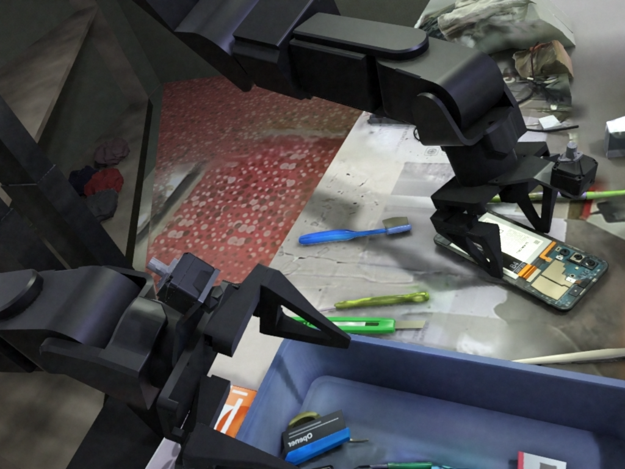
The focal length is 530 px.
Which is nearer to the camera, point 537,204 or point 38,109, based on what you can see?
point 537,204

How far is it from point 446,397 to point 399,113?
0.262 m

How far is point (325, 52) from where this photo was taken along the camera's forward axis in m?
0.521

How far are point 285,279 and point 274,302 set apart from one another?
0.019 m

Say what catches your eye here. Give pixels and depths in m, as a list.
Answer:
- silver tweezers (591, 356): 0.445 m
- green utility knife (375, 325): 0.532 m
- opener package (321, 433): 0.450 m
- yellow green screwdriver (371, 301): 0.552 m

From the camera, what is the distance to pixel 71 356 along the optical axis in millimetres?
345

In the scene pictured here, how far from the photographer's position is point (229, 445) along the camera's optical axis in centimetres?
31.4

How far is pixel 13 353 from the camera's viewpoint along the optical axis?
41.8cm

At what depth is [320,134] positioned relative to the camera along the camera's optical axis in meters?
2.396

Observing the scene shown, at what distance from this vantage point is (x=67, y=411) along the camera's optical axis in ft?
5.176

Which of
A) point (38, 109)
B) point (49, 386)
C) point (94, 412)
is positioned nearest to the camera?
point (94, 412)

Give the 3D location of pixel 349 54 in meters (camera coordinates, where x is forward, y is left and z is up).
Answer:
(0.503, -0.035, 0.172)

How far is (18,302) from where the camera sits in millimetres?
378

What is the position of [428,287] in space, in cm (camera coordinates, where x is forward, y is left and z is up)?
(55.5, -12.2, -5.6)

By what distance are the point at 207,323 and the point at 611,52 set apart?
728 mm

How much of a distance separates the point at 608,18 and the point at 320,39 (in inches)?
22.77

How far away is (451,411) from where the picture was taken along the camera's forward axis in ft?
1.476

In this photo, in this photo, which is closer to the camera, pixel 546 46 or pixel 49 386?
pixel 546 46
